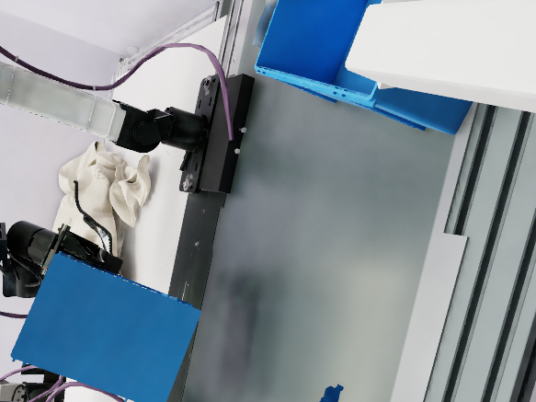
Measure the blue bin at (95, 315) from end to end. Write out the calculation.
Real size ≈ 19.1 cm
Edge pixels: (32, 304), (180, 364)
Size in the image = √((180 - 32)² + (364 - 304)²) = 160 px
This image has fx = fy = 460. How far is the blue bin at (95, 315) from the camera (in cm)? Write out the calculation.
Depth = focal length × real size / size in the image = 460 × 19.1 / 160 = 54.9 cm
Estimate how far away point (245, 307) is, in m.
0.653
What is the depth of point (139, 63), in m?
0.764
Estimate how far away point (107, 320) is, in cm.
55.9
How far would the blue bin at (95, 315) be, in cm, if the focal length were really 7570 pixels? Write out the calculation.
Depth = focal length × real size / size in the image = 7570 × 19.1 / 160 = 903.7 cm
